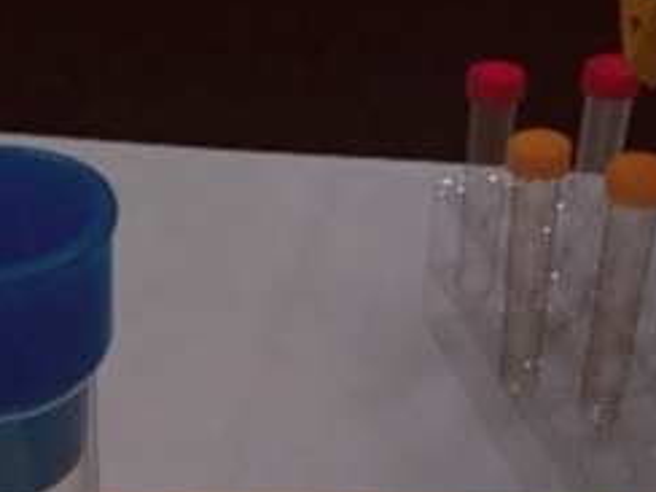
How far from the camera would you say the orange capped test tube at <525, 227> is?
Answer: Somewhere near 0.40 meters.
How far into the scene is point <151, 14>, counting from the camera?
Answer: The camera is 1.46 meters from point <151, 14>.
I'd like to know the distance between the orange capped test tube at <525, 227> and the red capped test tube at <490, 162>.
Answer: Roughly 0.05 meters in a straight line.
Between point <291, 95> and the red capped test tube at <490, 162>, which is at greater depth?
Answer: Point <291, 95> lies farther out.
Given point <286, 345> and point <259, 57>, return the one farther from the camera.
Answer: My answer is point <259, 57>.
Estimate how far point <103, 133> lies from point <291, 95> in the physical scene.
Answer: Close to 0.31 meters.
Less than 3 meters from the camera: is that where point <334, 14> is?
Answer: Yes
